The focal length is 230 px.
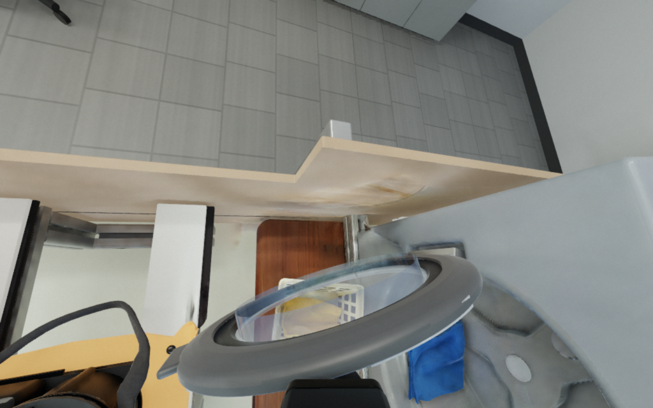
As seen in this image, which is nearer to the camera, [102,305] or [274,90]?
[102,305]

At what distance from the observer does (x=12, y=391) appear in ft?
0.618

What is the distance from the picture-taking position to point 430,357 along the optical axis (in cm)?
34.8

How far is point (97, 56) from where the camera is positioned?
1176 mm

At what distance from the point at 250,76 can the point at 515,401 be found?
5.653 feet

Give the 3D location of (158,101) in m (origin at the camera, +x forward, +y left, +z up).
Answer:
(1.229, 0.890, 0.545)

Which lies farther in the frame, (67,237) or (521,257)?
(67,237)

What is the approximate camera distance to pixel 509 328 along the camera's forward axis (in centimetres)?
30.6

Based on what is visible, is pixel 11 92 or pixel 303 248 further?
pixel 11 92

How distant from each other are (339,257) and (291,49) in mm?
1684

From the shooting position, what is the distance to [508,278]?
196 mm

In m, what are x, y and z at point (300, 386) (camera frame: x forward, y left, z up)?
(0.065, 0.007, -0.051)

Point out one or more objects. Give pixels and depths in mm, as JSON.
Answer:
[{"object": "round washing machine door", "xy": [313, 308], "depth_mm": 140}]

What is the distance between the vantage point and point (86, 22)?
1194mm

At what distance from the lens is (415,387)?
1.044 feet

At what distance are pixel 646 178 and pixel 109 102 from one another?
1.685 m

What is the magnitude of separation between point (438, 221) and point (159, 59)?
167.5 centimetres

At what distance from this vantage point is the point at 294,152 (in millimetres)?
1445
